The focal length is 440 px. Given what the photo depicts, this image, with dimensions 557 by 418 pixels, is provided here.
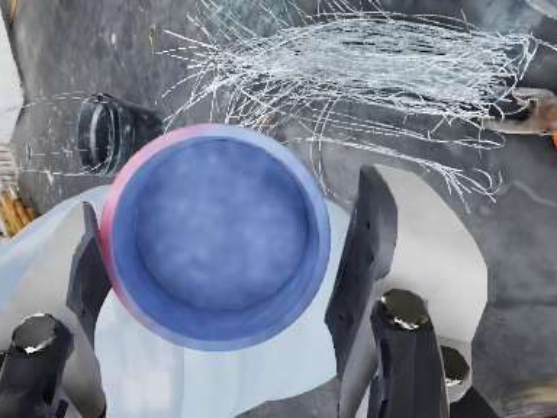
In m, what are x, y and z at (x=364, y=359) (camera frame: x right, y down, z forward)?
(0.016, 0.028, 0.084)

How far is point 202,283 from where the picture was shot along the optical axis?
14.3 cm

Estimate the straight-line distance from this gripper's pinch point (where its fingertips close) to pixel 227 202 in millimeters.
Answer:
12

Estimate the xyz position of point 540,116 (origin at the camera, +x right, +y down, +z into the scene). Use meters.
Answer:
(0.205, -0.073, 0.363)

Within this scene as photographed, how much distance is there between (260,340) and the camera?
0.12m

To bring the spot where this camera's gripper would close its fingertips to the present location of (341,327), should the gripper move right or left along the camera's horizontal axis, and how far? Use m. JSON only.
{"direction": "right", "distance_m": 0.034}

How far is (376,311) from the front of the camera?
0.255ft

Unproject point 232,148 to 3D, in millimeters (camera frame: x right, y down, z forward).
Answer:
(-15, -19, 138)

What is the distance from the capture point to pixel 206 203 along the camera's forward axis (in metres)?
0.14

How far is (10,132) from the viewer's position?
1498 mm

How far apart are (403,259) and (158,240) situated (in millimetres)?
85

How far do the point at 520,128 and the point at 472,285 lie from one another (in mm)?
342

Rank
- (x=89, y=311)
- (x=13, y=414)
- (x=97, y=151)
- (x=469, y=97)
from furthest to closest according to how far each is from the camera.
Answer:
(x=97, y=151)
(x=469, y=97)
(x=89, y=311)
(x=13, y=414)

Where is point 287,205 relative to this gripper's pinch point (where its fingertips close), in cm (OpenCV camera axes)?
(2.0, 0.0, 1.3)

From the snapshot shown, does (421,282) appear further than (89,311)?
No

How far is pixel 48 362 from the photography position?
0.07m

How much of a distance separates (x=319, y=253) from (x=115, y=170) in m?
0.68

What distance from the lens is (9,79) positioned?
4.456 feet

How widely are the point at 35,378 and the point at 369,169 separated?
0.07 meters

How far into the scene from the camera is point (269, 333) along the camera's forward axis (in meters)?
0.12

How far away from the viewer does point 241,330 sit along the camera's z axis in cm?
12.5

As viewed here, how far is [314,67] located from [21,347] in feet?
1.48

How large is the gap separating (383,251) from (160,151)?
0.06 metres

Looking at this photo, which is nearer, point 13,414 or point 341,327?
point 13,414

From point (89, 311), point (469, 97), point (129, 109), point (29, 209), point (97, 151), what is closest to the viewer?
point (89, 311)

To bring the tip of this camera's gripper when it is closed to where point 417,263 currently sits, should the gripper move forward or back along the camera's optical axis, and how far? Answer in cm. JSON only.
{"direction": "back", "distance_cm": 4.7}

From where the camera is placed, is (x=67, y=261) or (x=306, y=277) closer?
(x=67, y=261)
